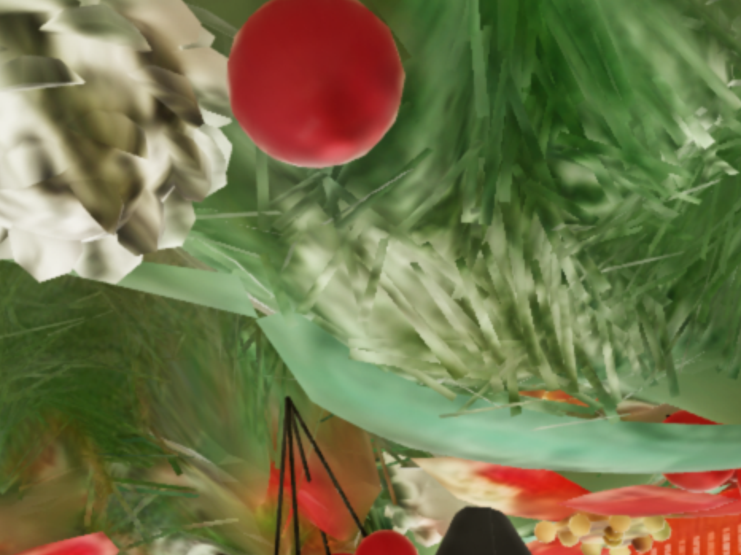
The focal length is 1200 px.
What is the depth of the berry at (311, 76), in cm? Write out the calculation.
Actual span ≈ 1.7 cm
Opposite edges: (248, 20), (381, 138)
Span in pixels = sqrt((381 - 248)^2 + (138 - 20)^2) = 178 px
Distance = focal length * actual span / span in pixels = 1200 * 1.7 / 178 = 11.5 cm
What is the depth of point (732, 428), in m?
0.170
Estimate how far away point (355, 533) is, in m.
0.267
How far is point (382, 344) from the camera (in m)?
0.144
